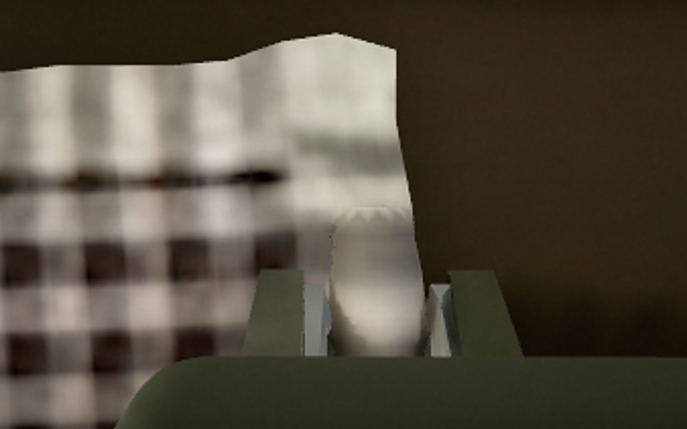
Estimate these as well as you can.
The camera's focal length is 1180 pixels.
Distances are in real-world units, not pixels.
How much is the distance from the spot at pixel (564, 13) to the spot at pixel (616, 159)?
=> 21 mm.
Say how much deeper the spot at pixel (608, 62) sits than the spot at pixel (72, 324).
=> 36 mm.
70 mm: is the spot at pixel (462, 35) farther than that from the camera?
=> Yes.
